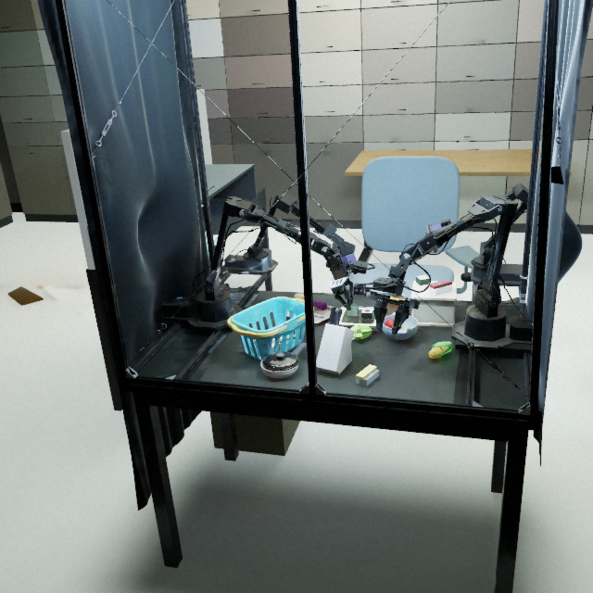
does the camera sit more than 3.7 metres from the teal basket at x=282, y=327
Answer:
No
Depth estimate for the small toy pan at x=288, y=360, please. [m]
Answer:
About 1.99 metres
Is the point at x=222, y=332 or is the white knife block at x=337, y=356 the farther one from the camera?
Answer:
The point at x=222, y=332
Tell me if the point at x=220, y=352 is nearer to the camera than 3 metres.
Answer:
Yes
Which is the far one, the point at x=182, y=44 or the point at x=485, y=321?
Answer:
The point at x=182, y=44
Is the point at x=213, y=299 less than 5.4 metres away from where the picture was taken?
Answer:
Yes
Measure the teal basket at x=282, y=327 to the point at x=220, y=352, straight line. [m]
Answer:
About 0.26 metres
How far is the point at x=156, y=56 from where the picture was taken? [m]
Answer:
About 2.15 metres
